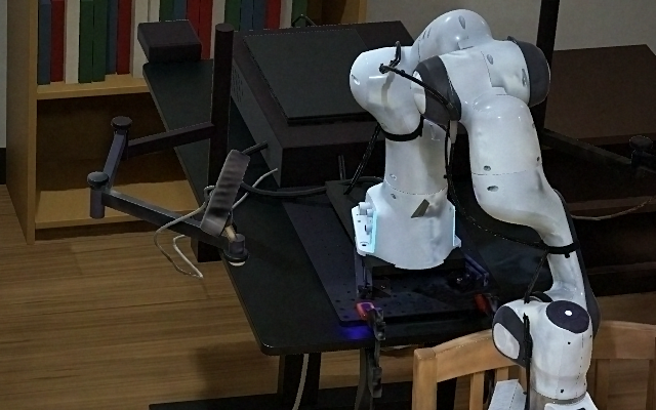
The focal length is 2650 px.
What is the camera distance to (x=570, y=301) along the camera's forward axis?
405.6cm

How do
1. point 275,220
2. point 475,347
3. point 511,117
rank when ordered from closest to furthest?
point 511,117, point 475,347, point 275,220

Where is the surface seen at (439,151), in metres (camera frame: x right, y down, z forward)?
(0.188, -0.091, 4.472)

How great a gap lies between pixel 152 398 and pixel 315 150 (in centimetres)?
111.6

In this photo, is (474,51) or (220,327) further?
(220,327)

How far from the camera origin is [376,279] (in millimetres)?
4583

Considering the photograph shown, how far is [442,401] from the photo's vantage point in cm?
462.1

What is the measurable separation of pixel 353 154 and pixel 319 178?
77mm

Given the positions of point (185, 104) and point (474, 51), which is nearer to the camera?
point (474, 51)

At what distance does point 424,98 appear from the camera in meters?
4.085

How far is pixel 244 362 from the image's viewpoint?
5910mm

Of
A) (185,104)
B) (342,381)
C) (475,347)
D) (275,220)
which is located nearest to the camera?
(475,347)

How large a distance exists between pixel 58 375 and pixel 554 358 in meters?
2.026

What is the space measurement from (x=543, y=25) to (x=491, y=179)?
0.792 meters

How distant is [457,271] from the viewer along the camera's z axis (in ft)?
15.150

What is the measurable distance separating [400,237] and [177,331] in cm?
154.8

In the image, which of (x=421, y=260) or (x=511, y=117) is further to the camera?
(x=421, y=260)

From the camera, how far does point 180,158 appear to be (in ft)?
16.260

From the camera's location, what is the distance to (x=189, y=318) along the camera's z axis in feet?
19.856

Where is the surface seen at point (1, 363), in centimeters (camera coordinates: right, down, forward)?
(-72.0, 34.9, 584.1)

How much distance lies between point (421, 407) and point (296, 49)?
3.233ft

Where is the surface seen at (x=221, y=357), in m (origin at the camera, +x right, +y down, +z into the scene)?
(-0.237, 0.340, 5.922)

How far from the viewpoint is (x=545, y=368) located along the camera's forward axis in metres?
4.038
